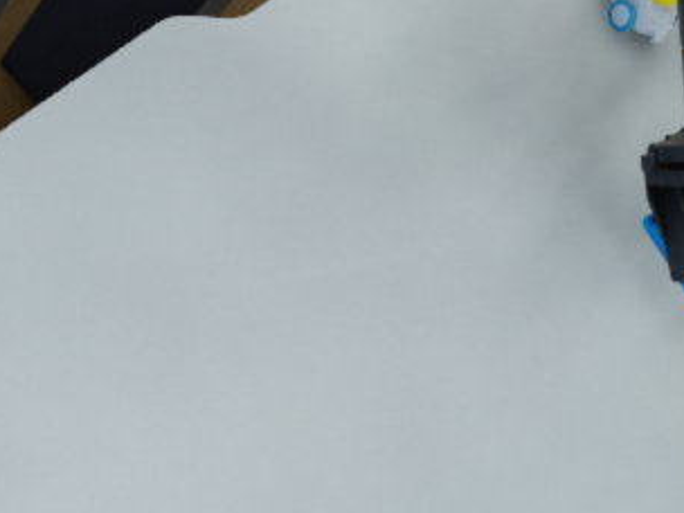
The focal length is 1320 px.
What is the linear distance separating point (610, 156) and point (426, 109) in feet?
0.55

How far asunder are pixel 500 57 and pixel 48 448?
45.7 centimetres

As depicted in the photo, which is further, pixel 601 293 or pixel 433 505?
pixel 601 293

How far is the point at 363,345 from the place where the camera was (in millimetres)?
744

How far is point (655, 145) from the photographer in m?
0.83

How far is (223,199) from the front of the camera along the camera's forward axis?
73.3cm

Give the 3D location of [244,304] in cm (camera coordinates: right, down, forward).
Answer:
(-5.2, 2.6, 70.9)

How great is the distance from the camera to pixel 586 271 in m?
0.88

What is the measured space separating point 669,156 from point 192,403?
0.35m

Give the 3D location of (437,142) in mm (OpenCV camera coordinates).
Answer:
(61, -72, 850)

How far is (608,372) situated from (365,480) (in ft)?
0.72

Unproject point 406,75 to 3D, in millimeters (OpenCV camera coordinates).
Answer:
(42, -116, 861)

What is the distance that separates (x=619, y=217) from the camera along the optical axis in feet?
3.03

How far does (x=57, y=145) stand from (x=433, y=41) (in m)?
0.30

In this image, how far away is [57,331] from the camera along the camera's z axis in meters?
0.64

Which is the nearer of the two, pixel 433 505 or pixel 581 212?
pixel 433 505

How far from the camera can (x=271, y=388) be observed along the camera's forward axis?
0.70 meters

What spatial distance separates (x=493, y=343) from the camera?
80.2 cm

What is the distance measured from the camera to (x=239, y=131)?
760mm

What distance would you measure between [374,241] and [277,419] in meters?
0.14
